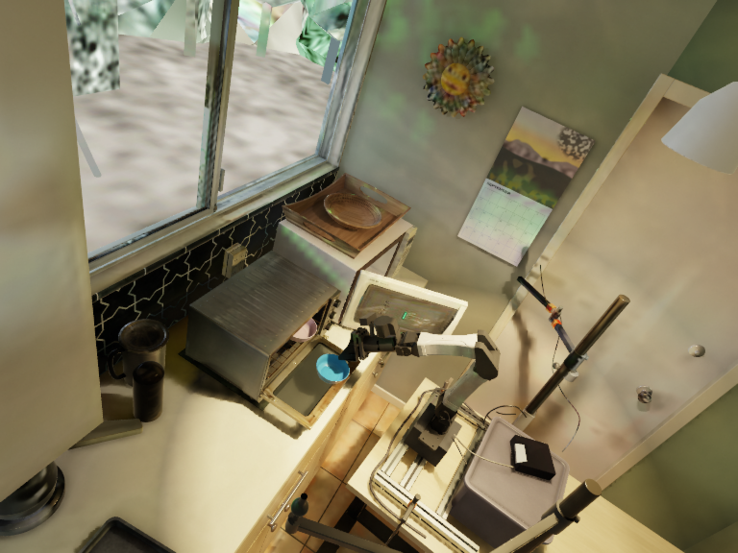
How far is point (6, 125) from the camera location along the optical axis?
0.424m

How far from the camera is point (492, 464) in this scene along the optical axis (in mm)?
1482

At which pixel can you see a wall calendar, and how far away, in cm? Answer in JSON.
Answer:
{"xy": [531, 150], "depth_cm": 178.2}

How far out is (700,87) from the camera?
1476 mm

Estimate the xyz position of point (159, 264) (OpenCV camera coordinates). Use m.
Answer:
(-0.626, -0.036, 1.337)

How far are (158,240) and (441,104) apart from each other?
121.9cm

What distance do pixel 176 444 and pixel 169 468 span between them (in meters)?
0.071

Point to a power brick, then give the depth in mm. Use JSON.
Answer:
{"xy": [531, 463], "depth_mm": 1468}

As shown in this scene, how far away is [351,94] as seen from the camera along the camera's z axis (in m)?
2.010

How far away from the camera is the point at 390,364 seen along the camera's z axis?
265.7cm

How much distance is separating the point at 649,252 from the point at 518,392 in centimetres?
96.9

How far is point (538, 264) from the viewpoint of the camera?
1.971 metres

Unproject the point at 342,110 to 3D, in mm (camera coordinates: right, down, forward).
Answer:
(-122, -767, 2063)

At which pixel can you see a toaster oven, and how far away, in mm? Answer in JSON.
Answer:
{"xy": [244, 306], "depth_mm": 1399}

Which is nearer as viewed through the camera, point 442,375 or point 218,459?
point 218,459

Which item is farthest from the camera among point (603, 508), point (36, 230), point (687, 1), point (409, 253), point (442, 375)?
point (442, 375)

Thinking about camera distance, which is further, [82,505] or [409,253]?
[409,253]

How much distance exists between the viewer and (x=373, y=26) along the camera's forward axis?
183.8 cm

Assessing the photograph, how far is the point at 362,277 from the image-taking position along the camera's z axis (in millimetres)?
1651

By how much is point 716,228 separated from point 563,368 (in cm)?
76.6
